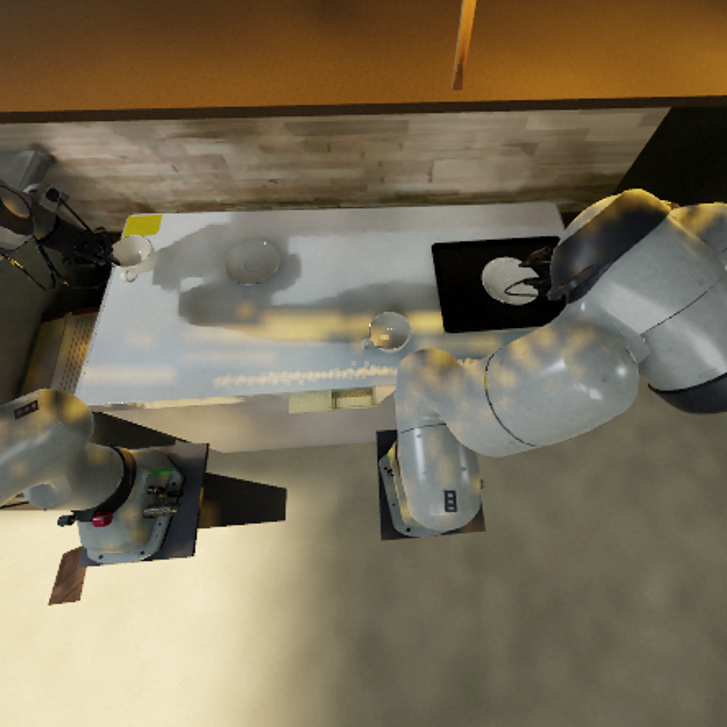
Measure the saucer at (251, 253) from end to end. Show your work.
Physical size ~ 15.0 cm
Edge pixels: (225, 262), (278, 262)
Size in pixels = 278 - 225 = 53 px
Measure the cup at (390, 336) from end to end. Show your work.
Physical size ~ 10.9 cm
Edge pixels: (369, 325), (406, 344)
Size in pixels = sqrt((406 - 369)**2 + (344 - 325)**2) = 42 px
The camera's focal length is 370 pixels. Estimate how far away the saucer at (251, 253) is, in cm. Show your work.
Depth = focal length * physical size / size in pixels = 370 * 15.0 / 53 = 104.7 cm
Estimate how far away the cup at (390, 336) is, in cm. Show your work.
Depth = focal length * physical size / size in pixels = 370 * 10.9 / 42 = 96.0 cm
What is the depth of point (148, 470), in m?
0.750
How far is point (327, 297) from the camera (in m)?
1.055
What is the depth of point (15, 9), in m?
0.646
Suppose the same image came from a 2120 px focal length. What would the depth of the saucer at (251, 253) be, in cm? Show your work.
Depth = focal length * physical size / size in pixels = 2120 * 15.0 / 53 = 600.0 cm
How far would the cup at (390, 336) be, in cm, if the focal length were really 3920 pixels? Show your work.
Depth = focal length * physical size / size in pixels = 3920 * 10.9 / 42 = 1017.3 cm
